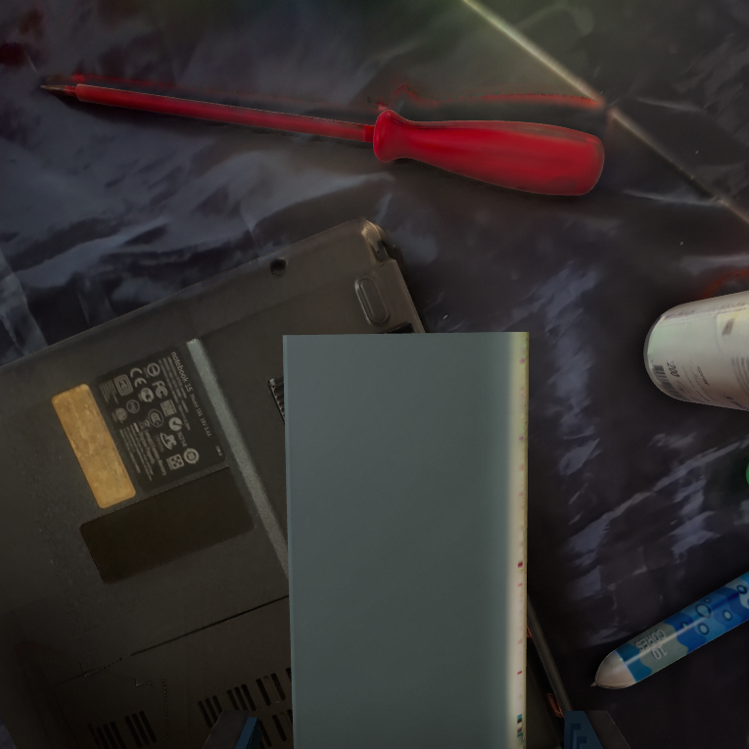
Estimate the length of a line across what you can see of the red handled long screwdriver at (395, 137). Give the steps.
Physical size ≈ 26.0 cm
Opposite edges: (40, 87), (603, 167)
Apparent size = √((603 − 40)² + (167 − 87)²) = 569 px
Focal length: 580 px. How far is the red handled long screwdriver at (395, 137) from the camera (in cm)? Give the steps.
Distance = focal length × physical size ÷ apparent size = 580 × 26.0 ÷ 569 = 26.5 cm
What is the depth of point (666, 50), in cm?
27.1
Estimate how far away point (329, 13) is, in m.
0.271
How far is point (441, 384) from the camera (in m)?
0.104
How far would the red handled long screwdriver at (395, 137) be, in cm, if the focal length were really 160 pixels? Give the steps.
Distance = focal length × physical size ÷ apparent size = 160 × 26.0 ÷ 569 = 7.3 cm
